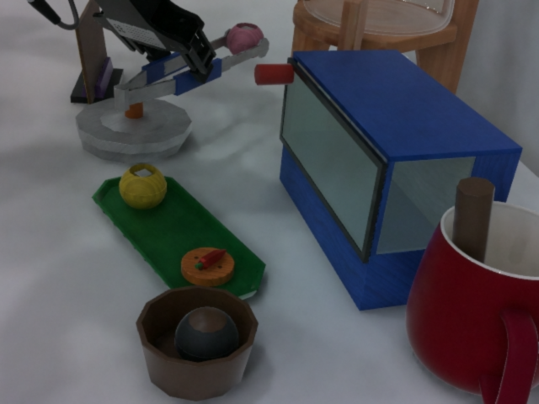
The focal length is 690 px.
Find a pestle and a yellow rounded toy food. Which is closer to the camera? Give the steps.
Pestle: pixel (471, 237), depth ≈ 36.6 cm
Yellow rounded toy food: pixel (141, 188), depth ≈ 51.7 cm
Compare the depths: 36.6 < 51.7
Answer: pestle
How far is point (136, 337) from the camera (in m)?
0.416
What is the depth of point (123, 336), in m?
0.416
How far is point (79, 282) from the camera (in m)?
0.456
